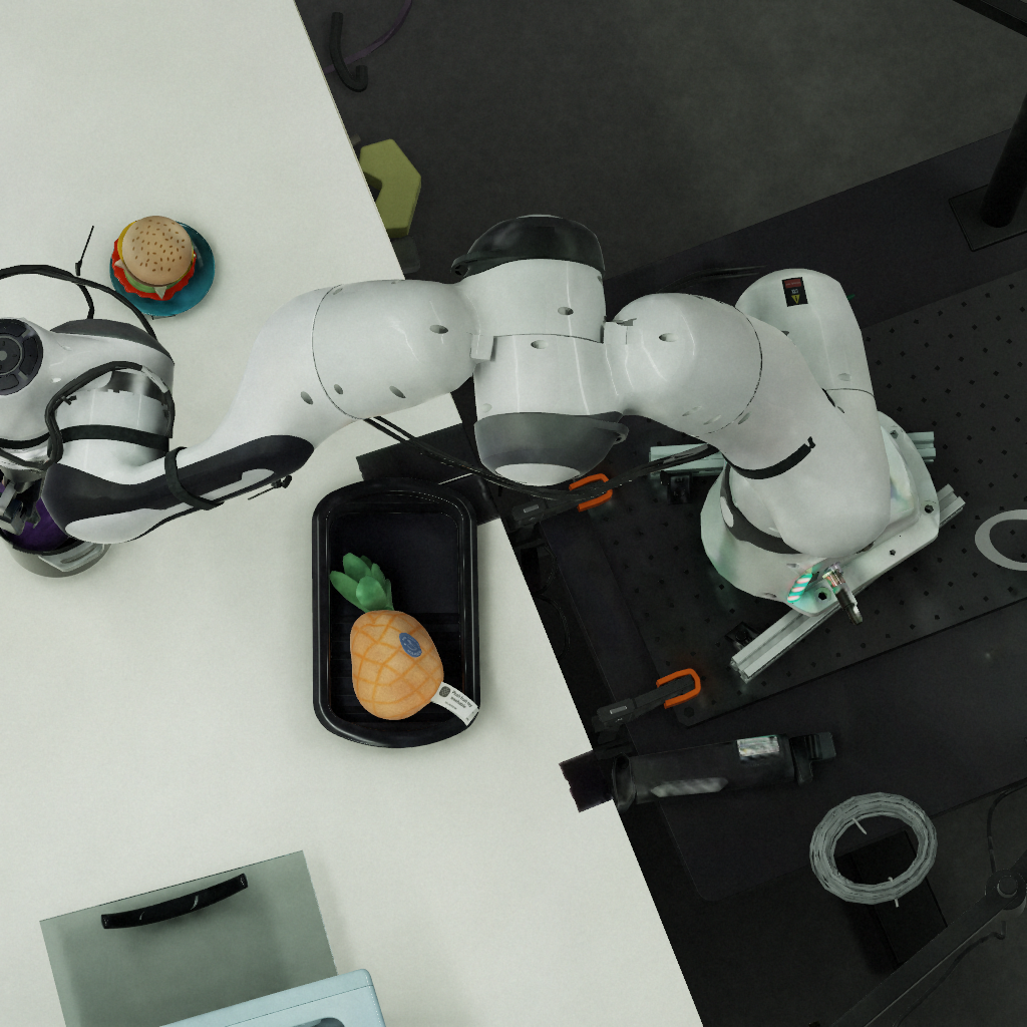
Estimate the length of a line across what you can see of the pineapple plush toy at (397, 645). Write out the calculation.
Actual size ≈ 8.0 cm
Edges: (352, 676), (424, 628)
Apparent size = √((424 − 352)² + (676 − 628)²) = 87 px
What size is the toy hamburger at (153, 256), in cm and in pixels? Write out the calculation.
Actual size ≈ 8.1 cm
Edges: (146, 297), (161, 215)
Apparent size = √((161 − 146)² + (297 − 215)²) = 83 px
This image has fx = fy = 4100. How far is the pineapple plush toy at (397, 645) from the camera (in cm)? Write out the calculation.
Depth = focal length × actual size / apparent size = 4100 × 8.0 / 87 = 377.0 cm
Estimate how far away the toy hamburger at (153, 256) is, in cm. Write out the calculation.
Depth = focal length × actual size / apparent size = 4100 × 8.1 / 83 = 400.1 cm
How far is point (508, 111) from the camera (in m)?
4.80
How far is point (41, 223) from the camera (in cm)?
391.2
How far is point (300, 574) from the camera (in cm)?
381.7
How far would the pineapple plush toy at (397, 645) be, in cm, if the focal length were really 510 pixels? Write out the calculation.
Depth = focal length × actual size / apparent size = 510 × 8.0 / 87 = 46.9 cm
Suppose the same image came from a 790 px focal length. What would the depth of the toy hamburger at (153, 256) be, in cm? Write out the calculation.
Depth = focal length × actual size / apparent size = 790 × 8.1 / 83 = 77.1 cm
